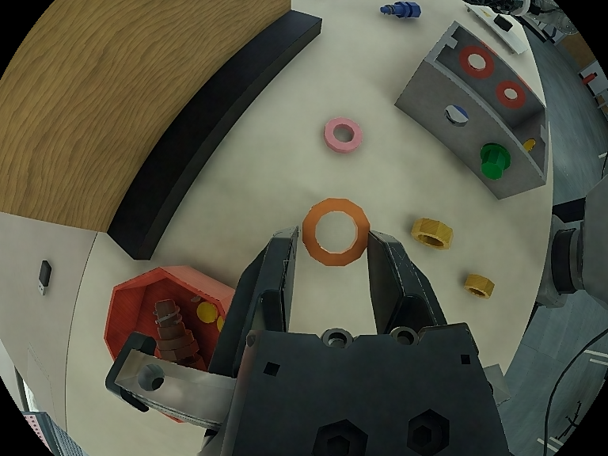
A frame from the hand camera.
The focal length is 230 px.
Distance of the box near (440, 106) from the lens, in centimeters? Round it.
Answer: 13 centimeters
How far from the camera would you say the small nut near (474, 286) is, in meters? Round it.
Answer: 0.13 meters
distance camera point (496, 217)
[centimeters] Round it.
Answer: 16 centimeters
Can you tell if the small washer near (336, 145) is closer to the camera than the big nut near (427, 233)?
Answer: No
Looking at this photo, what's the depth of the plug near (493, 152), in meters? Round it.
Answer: 0.12 meters
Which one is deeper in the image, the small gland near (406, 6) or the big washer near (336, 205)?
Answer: The small gland
